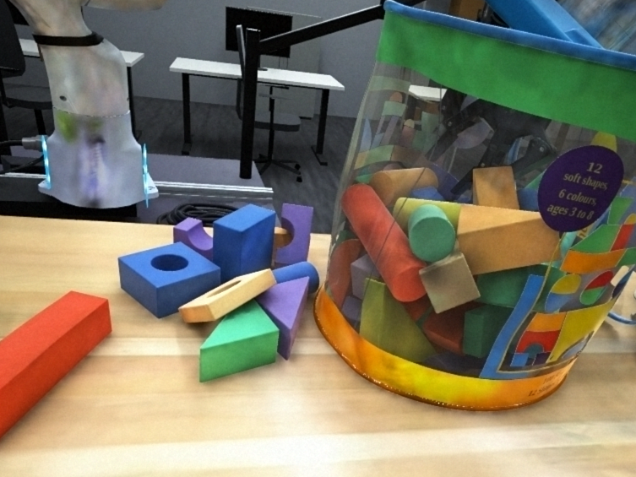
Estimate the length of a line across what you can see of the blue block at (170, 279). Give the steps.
Actual span ≈ 10.3 cm
Edges: (125, 291), (219, 267)
Span in pixels = sqrt((219 - 125)^2 + (291 - 267)^2) = 97 px
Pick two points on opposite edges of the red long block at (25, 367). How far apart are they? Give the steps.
Actual span ≈ 5.2 cm
Edges: (4, 338), (45, 394)
Span in pixels = sqrt((45 - 4)^2 + (394 - 338)^2) = 69 px
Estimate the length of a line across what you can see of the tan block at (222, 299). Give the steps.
Actual span ≈ 10.1 cm
Edges: (184, 320), (272, 274)
Span in pixels = sqrt((272 - 184)^2 + (320 - 274)^2) = 99 px
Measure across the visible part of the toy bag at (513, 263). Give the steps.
Actual span ≈ 29.1 cm
Edges: (476, 411), (570, 41)
Span in pixels = sqrt((570 - 476)^2 + (411 - 41)^2) = 382 px
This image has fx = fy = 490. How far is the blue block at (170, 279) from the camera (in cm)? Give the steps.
Distance from the camera = focal length * actual span / span in pixels = 490 * 10.3 / 97 = 52.0 cm
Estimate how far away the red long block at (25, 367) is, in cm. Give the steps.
Distance from the camera = focal length * actual span / span in pixels = 490 * 5.2 / 69 = 36.9 cm
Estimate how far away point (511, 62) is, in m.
0.319
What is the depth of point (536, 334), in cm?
40.9
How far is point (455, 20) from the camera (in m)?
0.332
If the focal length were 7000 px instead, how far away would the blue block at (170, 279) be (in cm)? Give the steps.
Distance from the camera = focal length * actual span / span in pixels = 7000 * 10.3 / 97 = 743.3 cm
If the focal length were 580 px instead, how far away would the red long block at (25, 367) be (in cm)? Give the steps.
Distance from the camera = focal length * actual span / span in pixels = 580 * 5.2 / 69 = 43.7 cm
